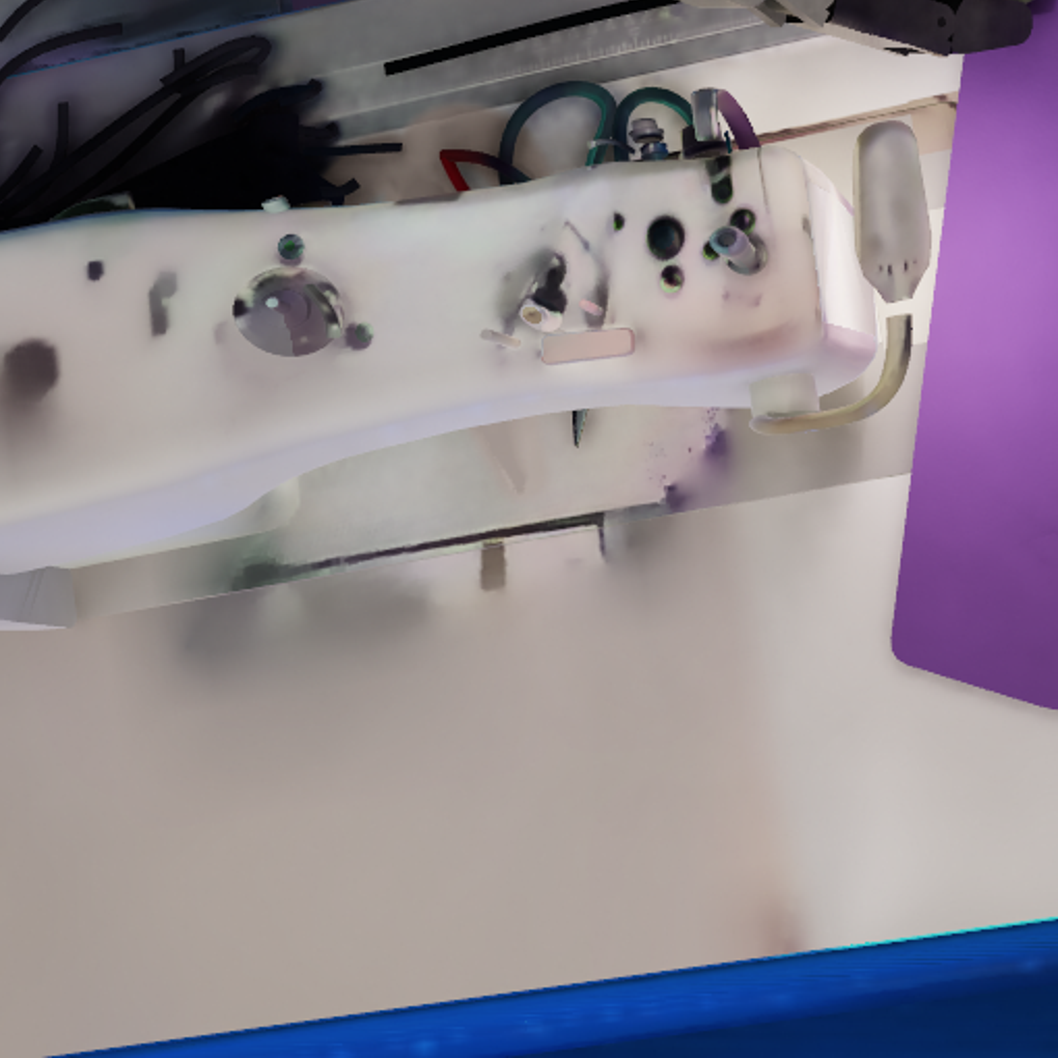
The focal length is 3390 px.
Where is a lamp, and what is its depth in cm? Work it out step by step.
Location: (897, 198)
Endpoints: (886, 120), (896, 302)
Span in pixels = sqrt((896 - 886)^2 + (302 - 120)^2) = 182 px
Physical span: about 8.1 cm
Depth = focal length * physical span / span in pixels = 3390 * 8.1 / 182 = 150.9 cm
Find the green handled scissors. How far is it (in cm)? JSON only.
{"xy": [617, 131], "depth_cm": 169.5}
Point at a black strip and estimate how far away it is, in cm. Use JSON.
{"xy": [563, 23], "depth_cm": 171.7}
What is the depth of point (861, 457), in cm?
165.1
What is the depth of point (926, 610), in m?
1.629
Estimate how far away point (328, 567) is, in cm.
172.7
